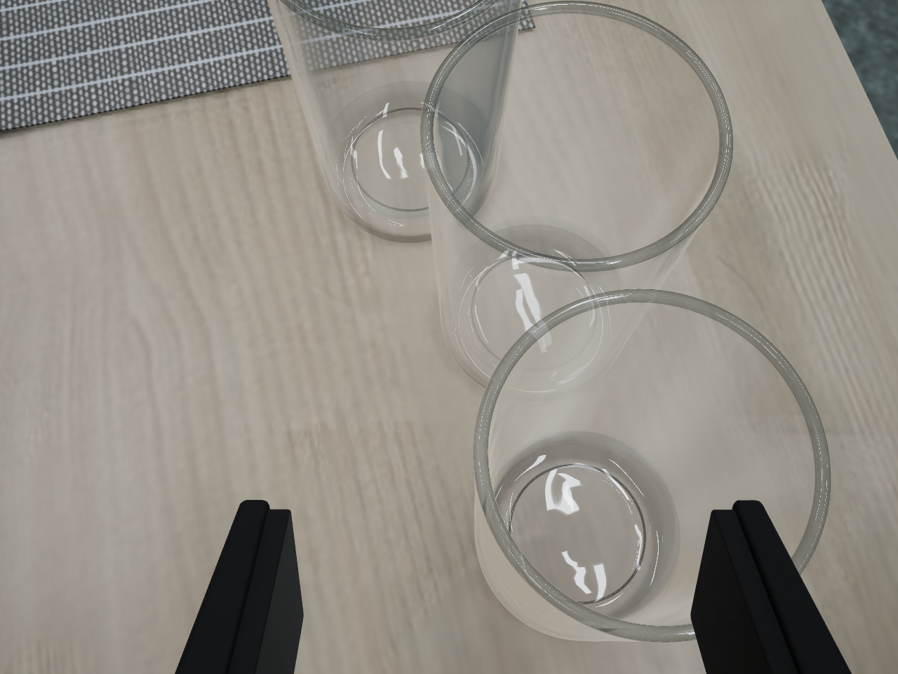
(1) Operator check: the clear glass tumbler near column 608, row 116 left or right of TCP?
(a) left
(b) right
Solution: b
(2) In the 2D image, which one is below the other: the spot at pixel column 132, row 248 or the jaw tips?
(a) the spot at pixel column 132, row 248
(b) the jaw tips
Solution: b
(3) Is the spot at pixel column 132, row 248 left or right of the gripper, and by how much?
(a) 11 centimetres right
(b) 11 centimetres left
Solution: b
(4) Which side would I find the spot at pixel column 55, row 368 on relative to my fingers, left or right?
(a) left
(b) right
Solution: a
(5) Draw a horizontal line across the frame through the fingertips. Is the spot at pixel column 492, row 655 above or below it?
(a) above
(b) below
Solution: b
